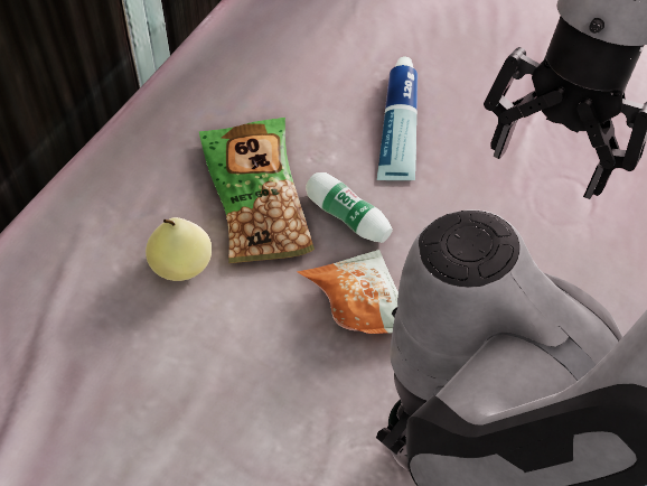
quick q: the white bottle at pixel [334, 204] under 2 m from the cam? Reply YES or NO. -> YES
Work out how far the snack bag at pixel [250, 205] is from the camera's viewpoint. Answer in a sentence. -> The depth is 1.24 m.
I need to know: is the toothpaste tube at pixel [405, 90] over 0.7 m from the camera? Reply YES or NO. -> YES
